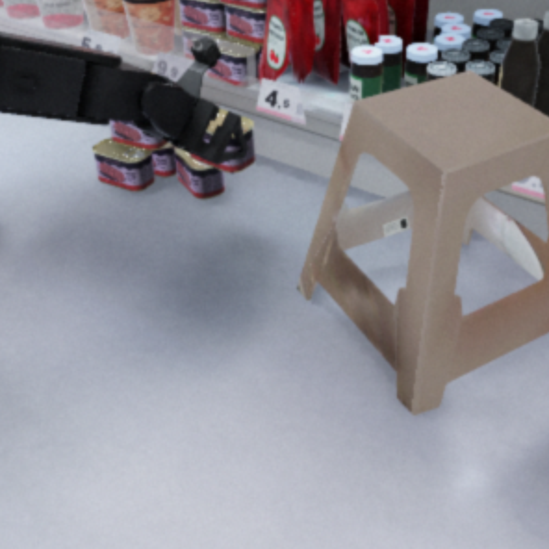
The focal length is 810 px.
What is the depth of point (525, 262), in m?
1.037
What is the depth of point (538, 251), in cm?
100.1
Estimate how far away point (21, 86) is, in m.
0.817
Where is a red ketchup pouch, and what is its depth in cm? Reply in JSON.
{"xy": [279, 38], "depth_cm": 125.6}
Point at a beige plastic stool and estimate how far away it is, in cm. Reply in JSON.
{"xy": [468, 154], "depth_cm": 82.3}
